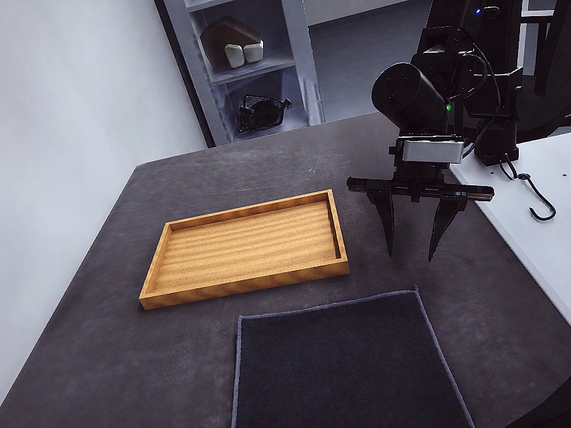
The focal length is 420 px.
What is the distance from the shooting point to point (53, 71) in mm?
836

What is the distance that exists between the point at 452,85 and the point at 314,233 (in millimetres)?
306

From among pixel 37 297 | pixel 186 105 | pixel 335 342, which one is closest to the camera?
pixel 335 342

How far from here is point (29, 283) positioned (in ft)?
2.16

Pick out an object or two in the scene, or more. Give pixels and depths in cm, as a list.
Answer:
- wooden tray wall (335, 215): 70.2 cm

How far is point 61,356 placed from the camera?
61.1 centimetres

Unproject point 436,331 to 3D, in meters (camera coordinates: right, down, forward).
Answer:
(0.180, 0.140, 0.509)

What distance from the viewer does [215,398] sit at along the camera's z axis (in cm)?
50.0

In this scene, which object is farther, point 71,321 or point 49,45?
point 49,45

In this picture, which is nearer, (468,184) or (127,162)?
(468,184)

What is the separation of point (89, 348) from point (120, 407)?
0.436 feet

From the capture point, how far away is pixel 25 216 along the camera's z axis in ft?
2.22

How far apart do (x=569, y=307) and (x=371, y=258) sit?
0.25 m

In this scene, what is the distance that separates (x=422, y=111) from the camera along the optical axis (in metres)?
0.49

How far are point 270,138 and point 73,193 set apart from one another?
0.48 metres

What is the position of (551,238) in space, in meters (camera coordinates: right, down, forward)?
(0.361, 0.033, 0.583)

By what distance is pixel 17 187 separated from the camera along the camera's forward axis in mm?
671

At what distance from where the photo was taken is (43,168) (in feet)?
2.44
